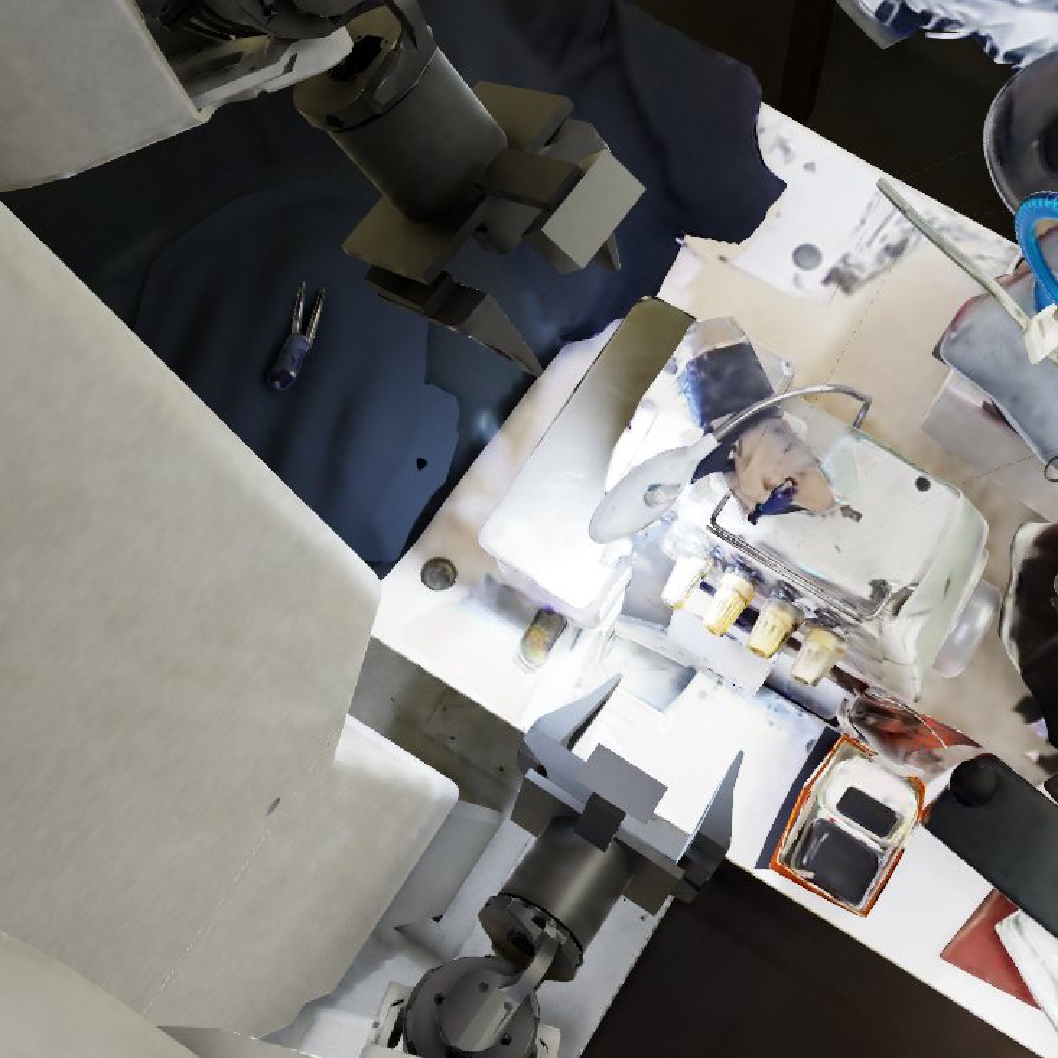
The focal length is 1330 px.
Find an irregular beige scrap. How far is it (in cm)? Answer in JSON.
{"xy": [801, 465], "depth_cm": 70.5}
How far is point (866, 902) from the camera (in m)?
0.849
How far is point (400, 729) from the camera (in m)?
1.380
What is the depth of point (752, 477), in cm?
69.5
